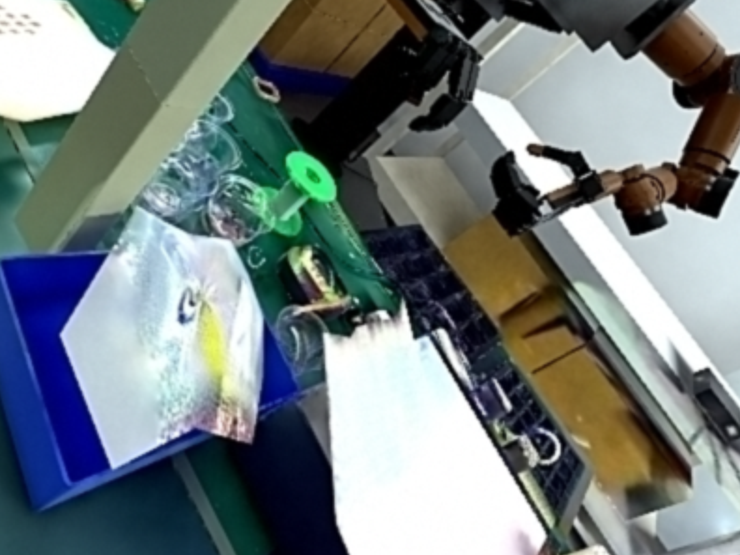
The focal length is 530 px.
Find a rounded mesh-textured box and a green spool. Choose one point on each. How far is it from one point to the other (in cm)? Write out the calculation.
Rounded mesh-textured box: at (329, 292), depth ≈ 62.4 cm
Green spool: at (320, 180), depth ≈ 66.1 cm
Offset in the image plane ≈ 13.6 cm
Depth offset = 66.1 − 62.4 = 3.7 cm
Straight-line distance = √(offset in the image plane² + depth offset²) = √(13.6² + 3.7²) = 14.1 cm
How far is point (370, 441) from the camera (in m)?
0.38
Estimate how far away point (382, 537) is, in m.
0.33
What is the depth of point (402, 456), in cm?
39.0
